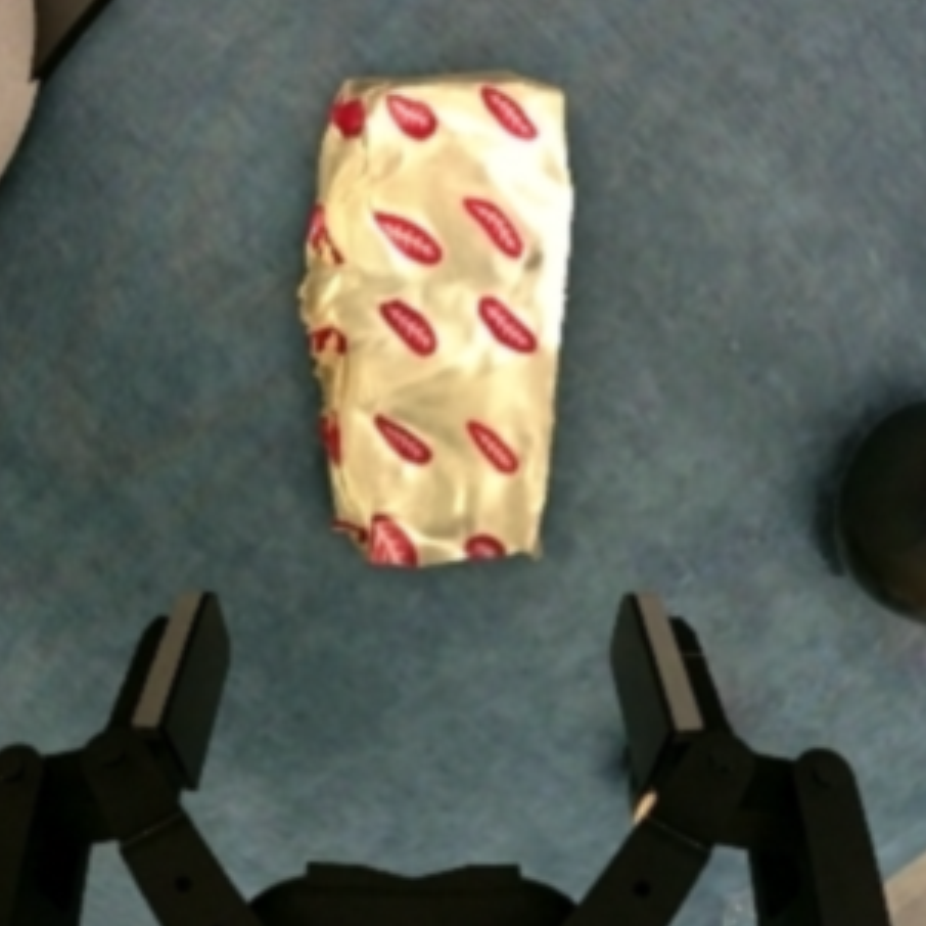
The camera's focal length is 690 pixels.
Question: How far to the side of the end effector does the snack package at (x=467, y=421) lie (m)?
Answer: right 0.014 m

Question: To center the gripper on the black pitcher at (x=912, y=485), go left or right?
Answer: right

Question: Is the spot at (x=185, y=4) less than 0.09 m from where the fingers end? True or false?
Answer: false

